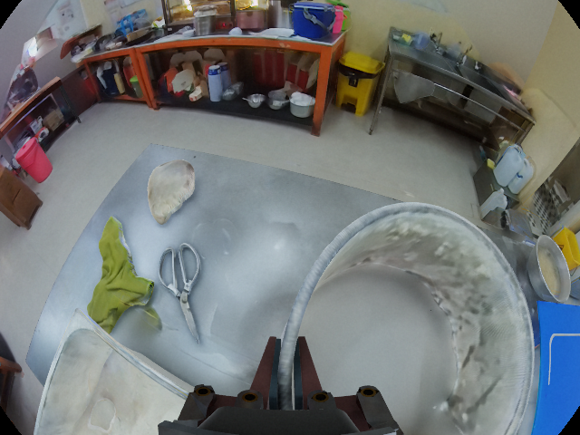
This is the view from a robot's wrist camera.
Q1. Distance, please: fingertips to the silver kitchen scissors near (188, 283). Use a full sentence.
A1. Distance from the claw tips to the silver kitchen scissors near (188, 283) is estimated at 35 centimeters.

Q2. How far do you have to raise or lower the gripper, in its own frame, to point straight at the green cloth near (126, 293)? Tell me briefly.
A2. You'd move 5 centimeters down.

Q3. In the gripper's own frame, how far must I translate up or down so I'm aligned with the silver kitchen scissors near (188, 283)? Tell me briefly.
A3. It's 3 centimeters down in the gripper's frame.

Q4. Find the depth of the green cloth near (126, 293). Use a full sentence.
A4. The camera is separated from the green cloth near (126, 293) by 38 centimeters.

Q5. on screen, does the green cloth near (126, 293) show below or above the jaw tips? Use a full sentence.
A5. In the frame, the green cloth near (126, 293) is above the jaw tips.

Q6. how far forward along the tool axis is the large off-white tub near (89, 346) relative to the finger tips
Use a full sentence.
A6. The gripper's remaining advance to be level with the large off-white tub near (89, 346) is 13 centimeters.

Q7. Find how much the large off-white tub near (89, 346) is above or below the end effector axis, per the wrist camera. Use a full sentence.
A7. The gripper's vertical error to the large off-white tub near (89, 346), expressed in its own frame, is 12 centimeters down.

